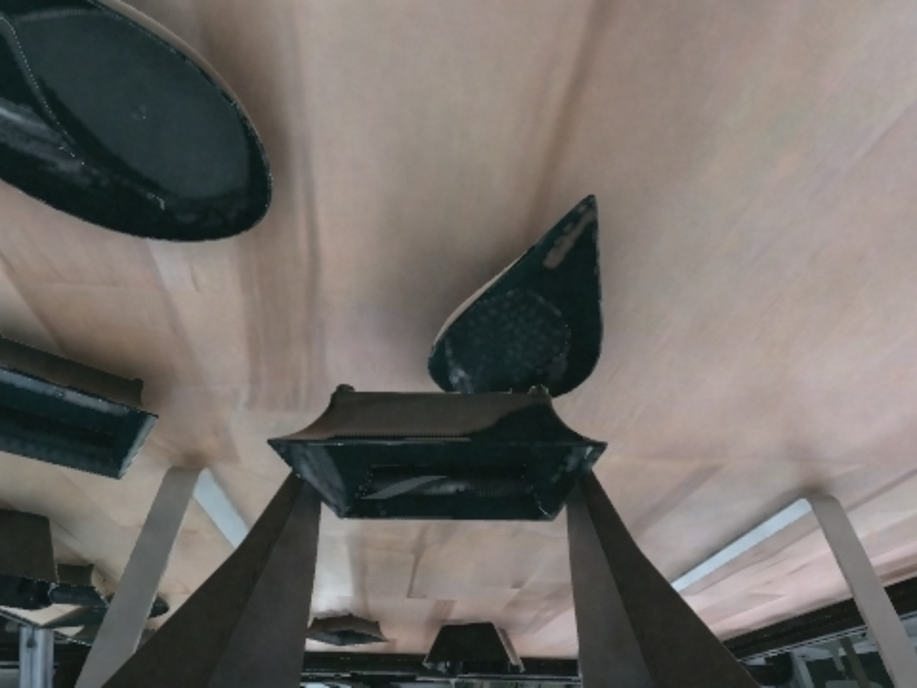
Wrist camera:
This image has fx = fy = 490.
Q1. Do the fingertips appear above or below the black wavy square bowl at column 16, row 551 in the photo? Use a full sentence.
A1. In the photo, the fingertips are above the black wavy square bowl at column 16, row 551.

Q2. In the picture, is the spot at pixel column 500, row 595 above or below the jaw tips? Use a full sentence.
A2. The spot at pixel column 500, row 595 appears below the jaw tips in the picture.

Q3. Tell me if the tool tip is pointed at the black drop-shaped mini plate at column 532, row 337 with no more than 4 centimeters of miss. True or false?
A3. True

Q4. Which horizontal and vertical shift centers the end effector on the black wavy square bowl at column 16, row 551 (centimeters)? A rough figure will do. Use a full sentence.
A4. To point right at the black wavy square bowl at column 16, row 551, I need to shift 22 centimeters to the left and 13 centimeters down.

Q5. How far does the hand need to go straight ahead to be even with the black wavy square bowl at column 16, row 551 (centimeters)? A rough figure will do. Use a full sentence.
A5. In the pointing direction, the distance still to close between the jaws and the black wavy square bowl at column 16, row 551 is 8 centimeters.

